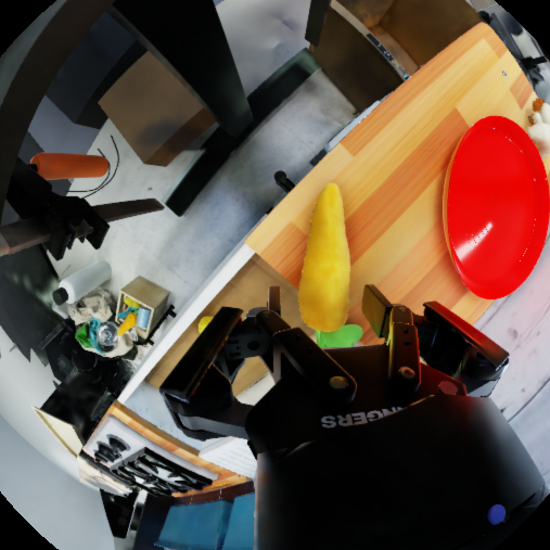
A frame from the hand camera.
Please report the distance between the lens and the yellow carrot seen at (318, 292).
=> Around 159 mm.
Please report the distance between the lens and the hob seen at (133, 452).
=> Around 299 mm.
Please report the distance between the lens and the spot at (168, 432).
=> Around 306 mm.
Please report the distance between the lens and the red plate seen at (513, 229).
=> Around 166 mm.
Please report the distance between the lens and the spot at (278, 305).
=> Around 133 mm.
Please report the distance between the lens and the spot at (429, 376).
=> Around 73 mm.
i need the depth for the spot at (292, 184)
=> Around 319 mm.
